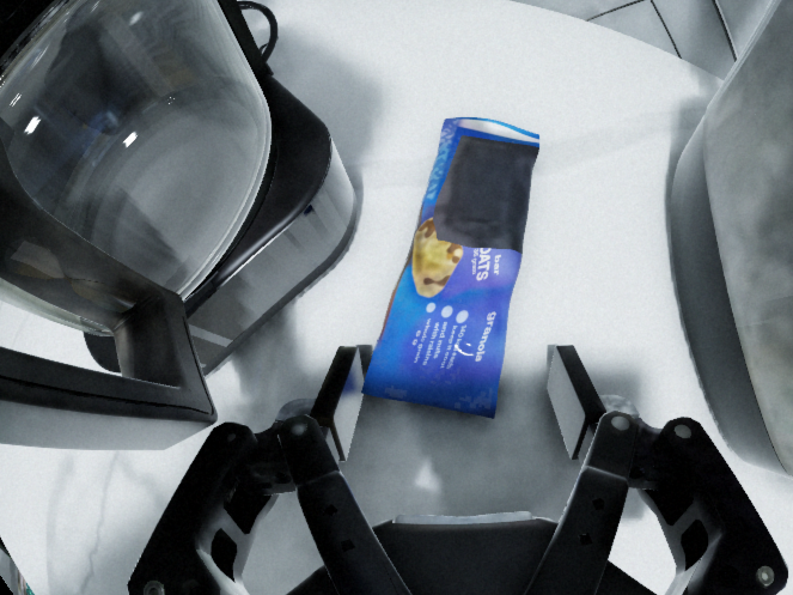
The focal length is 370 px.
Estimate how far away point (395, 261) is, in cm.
15.8
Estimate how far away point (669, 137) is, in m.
0.180
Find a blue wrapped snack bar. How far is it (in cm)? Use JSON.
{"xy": [441, 346], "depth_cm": 13.4}
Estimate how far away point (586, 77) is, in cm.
19.7
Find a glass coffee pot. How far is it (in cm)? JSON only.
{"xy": [134, 59], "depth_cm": 4.6}
